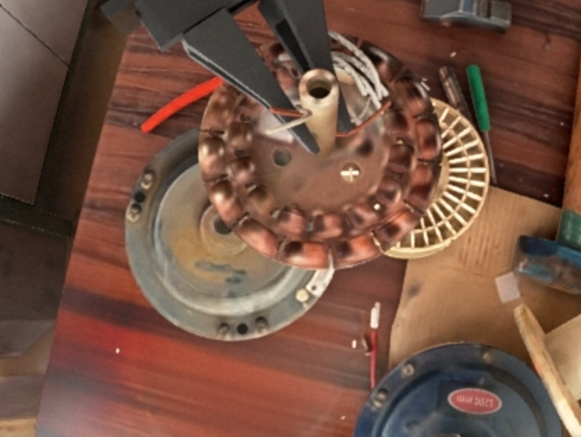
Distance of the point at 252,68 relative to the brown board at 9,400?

29.5 inches

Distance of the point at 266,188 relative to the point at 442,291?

11.2 inches

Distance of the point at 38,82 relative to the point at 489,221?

35.2 inches

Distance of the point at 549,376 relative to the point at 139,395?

14.3 inches

